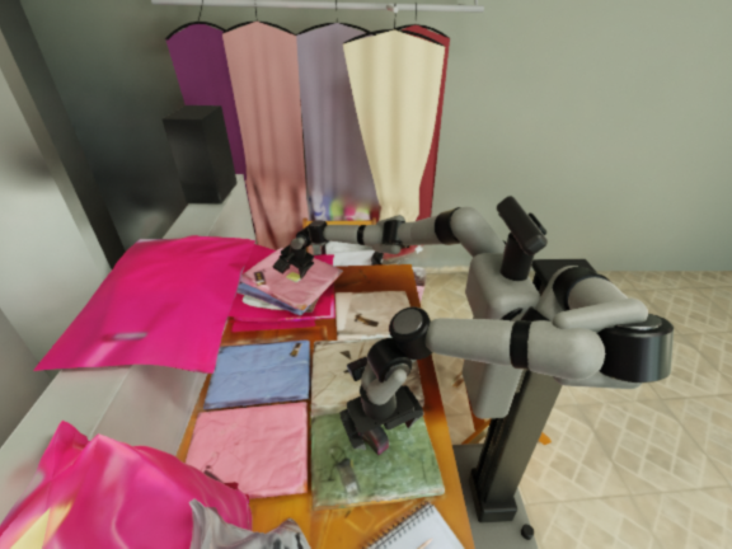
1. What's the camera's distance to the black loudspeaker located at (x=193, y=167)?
1.346 m
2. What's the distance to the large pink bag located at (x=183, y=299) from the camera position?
0.952 m
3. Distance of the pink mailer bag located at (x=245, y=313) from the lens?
1.396 m
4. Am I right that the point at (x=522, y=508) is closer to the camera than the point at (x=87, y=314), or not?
No
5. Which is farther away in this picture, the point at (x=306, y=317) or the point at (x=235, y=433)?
The point at (x=306, y=317)
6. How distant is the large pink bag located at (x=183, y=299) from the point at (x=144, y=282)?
0.135 m
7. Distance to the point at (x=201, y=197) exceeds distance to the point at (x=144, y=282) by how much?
0.406 m
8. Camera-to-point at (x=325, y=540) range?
0.839 m
